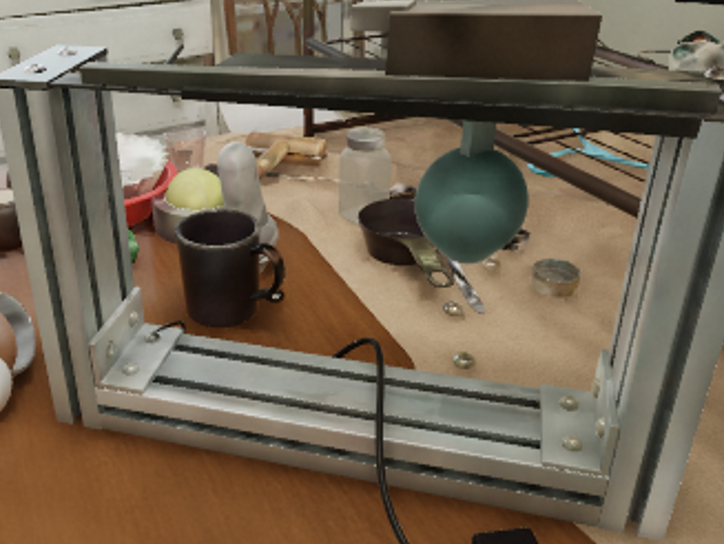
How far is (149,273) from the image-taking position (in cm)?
74.9

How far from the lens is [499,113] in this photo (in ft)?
1.29

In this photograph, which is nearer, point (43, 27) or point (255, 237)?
point (255, 237)

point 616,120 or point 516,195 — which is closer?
point 616,120

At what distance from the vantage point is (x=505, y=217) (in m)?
0.44

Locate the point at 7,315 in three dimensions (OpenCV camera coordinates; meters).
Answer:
(-0.289, 0.035, 0.599)

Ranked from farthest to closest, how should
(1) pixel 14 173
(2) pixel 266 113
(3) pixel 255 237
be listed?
1. (2) pixel 266 113
2. (3) pixel 255 237
3. (1) pixel 14 173

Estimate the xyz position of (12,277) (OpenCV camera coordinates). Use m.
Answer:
(-0.347, 0.006, 0.728)

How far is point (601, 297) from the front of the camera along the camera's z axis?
2.458 feet

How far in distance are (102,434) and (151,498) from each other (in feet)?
0.25

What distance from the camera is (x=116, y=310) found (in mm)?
550

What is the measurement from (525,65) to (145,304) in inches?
17.32

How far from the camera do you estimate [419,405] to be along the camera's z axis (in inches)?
21.18

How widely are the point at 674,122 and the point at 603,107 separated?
0.03 meters

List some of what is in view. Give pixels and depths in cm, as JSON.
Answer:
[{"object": "jar", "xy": [359, 189], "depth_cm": 82.7}]

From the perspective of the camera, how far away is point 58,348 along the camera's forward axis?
1.710ft

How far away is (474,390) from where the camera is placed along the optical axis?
555 millimetres

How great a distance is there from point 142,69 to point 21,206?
13.0 cm
